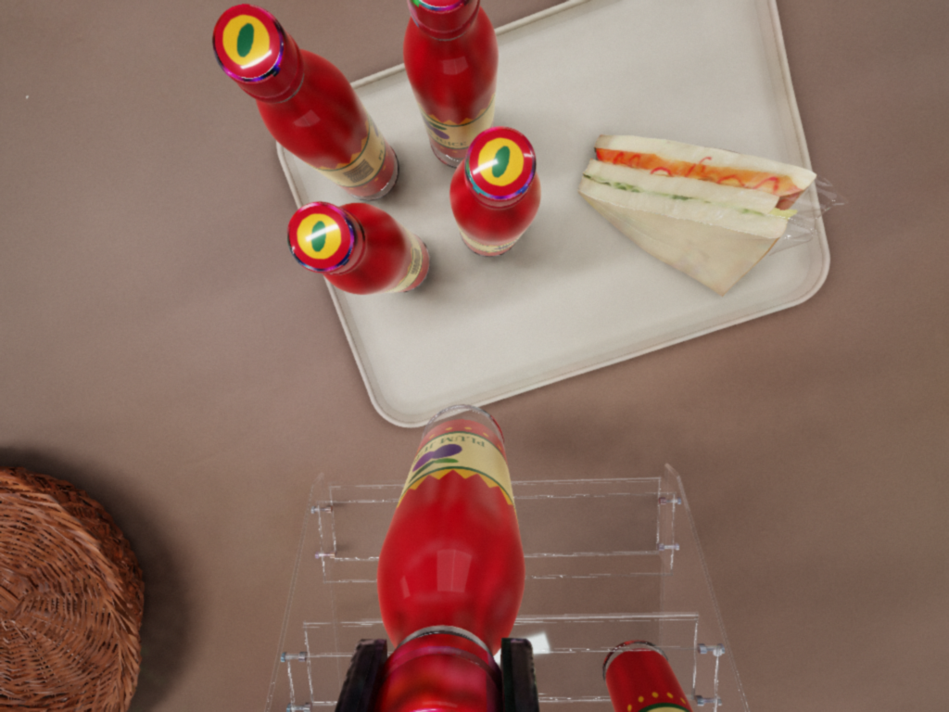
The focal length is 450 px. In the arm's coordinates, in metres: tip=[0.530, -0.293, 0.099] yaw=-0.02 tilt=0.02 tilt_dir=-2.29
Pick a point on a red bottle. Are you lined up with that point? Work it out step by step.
Red bottle: pixel (460, 586)
Where the gripper would land: (462, 467)
Error right in the image ≈ 0.004 m
Error up in the image ≈ 0.014 m (measured parallel to the ground, though from here the point appears below the landing spot)
Image right, in the arm's axes = (cos(yaw), sin(yaw)) = (cos(-0.02), sin(-0.02)) = (1.000, -0.020)
Image up, in the arm's axes = (-sin(yaw), cos(yaw)) = (0.020, 1.000)
Move = error right * image right + error up * image up = 0.004 * (1.000, -0.020) + 0.014 * (0.020, 1.000) = (0.004, 0.014) m
Target = tip + move = (0.530, -0.293) + (0.004, 0.014) = (0.534, -0.279) m
Distance to move = sqrt(0.004^2 + 0.014^2) = 0.015 m
Lined up (within 0.02 m)? 0.015 < 0.02, so yes
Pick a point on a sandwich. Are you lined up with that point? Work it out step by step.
Sandwich: pixel (712, 229)
Where the gripper would land: (462, 467)
Error right in the image ≈ 0.151 m
Error up in the image ≈ 0.125 m
Image right, in the arm's axes = (cos(yaw), sin(yaw)) = (cos(-0.02), sin(-0.02)) = (1.000, -0.020)
Image up, in the arm's axes = (-sin(yaw), cos(yaw)) = (0.020, 1.000)
Move = error right * image right + error up * image up = 0.151 * (1.000, -0.020) + 0.125 * (0.020, 1.000) = (0.153, 0.122) m
Target = tip + move = (0.530, -0.293) + (0.153, 0.122) = (0.683, -0.171) m
Distance to move = sqrt(0.153^2 + 0.122^2) = 0.196 m
Lined up (within 0.02 m)? 0.196 >= 0.02, so no
